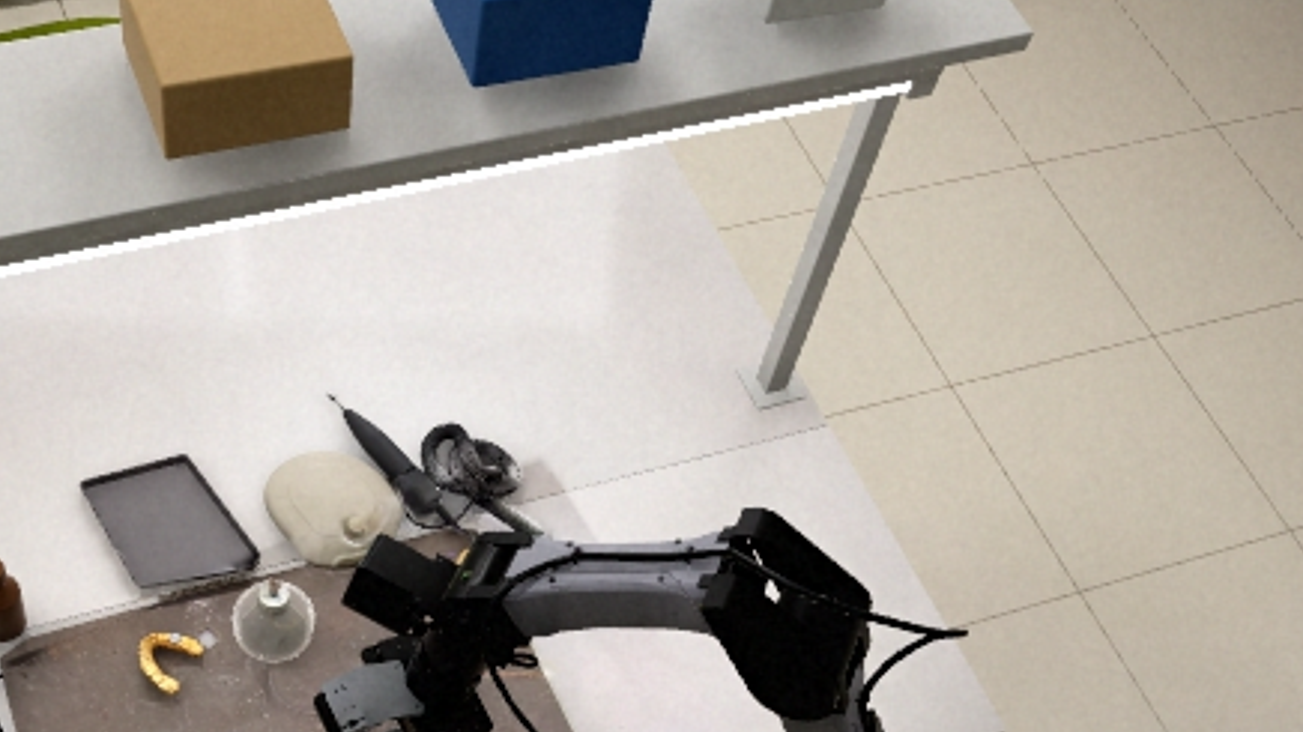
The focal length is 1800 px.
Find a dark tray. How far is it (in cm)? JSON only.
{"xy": [144, 533], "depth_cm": 166.9}
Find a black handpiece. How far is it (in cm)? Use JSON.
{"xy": [482, 485], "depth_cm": 172.8}
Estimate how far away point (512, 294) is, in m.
1.881
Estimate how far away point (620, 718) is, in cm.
163.1
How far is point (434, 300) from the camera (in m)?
1.864
